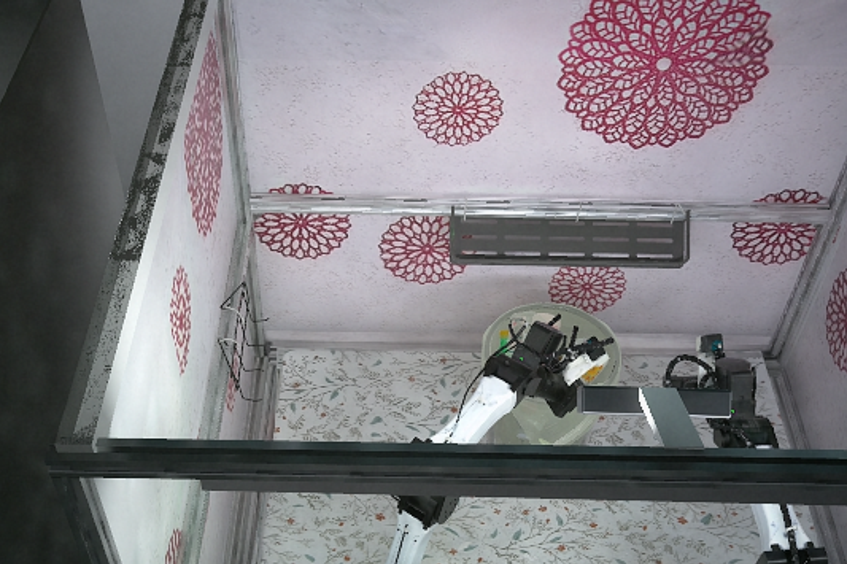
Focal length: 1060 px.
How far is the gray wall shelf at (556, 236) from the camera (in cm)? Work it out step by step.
Real span ≈ 48.9 cm
Endpoints: (449, 235), (689, 239)
Span in pixels = √((689 − 449)² + (239 − 235)²) = 240 px
Depth = focal length × real span ÷ span in pixels = 1060 × 48.9 ÷ 240 = 216.0 cm
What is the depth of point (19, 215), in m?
1.591
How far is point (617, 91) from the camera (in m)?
1.971
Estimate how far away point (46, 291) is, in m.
1.721
